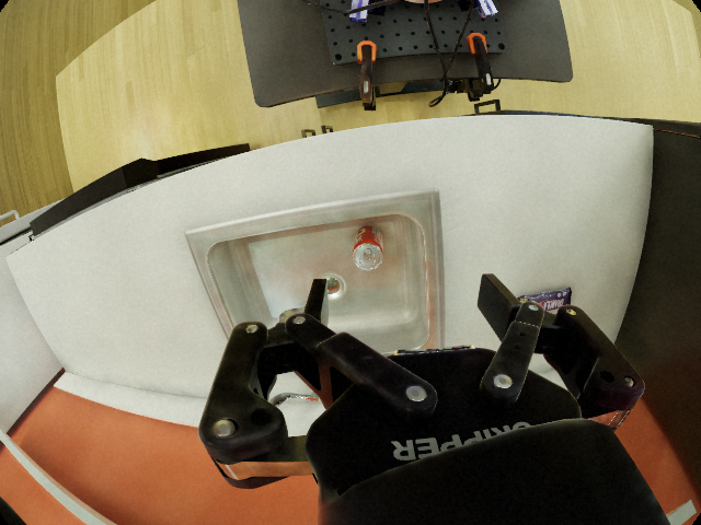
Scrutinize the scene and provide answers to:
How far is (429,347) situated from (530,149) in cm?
43.5

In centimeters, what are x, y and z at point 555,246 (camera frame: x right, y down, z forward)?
(39.7, -3.1, 48.0)

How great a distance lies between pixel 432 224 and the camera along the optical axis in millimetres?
484

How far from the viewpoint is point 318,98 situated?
1.11 metres

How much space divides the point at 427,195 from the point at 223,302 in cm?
45.9

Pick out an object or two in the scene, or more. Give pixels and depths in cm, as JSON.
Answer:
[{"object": "red can", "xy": [370, 236], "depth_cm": 54.2}, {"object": "black panel", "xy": [148, 174], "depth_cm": 58.2}]

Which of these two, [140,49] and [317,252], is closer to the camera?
[317,252]

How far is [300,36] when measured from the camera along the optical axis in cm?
39.3

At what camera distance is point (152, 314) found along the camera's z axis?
2.064ft

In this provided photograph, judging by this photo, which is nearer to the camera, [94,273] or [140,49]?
[94,273]

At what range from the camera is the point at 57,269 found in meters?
0.61

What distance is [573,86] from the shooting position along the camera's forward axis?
3.252 feet

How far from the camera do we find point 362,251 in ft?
1.72

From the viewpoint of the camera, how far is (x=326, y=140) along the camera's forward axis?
0.44 metres

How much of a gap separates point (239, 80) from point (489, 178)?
48.83 inches

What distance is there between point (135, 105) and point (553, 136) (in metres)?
1.85

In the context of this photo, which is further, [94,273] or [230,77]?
[230,77]

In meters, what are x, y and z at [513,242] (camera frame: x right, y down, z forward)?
(0.296, -0.037, 0.485)
